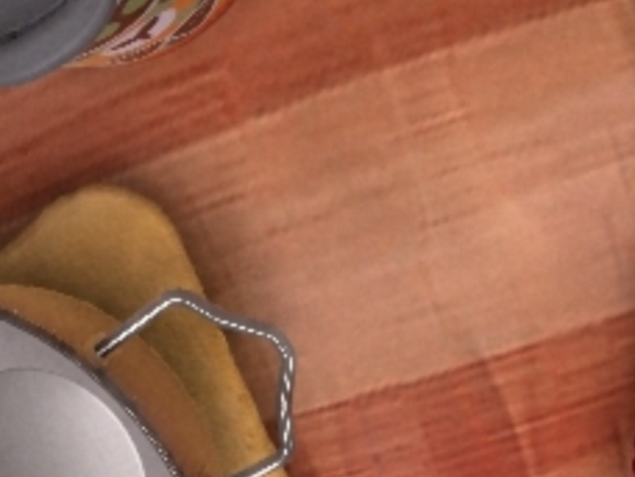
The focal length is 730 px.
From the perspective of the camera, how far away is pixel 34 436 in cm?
15.6

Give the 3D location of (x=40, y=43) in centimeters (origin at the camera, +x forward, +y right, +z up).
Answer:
(8.7, -3.6, 2.5)

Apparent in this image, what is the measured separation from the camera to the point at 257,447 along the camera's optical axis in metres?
0.152

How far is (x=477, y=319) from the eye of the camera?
0.150 m

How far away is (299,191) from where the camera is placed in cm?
14.9

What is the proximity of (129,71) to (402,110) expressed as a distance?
57 millimetres

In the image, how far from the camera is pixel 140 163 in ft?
0.497

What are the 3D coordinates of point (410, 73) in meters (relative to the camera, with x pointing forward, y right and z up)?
(0.140, 0.018, 0.032)

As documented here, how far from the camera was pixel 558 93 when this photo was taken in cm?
13.7

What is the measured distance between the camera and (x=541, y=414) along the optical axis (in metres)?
0.153

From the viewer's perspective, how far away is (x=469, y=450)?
15.8cm

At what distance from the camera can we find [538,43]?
135 millimetres

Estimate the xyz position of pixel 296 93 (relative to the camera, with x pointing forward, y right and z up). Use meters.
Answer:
(0.144, -0.004, 0.029)

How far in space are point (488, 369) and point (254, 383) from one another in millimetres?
52

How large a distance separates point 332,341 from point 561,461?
0.060 m

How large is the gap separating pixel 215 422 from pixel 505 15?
0.338 feet
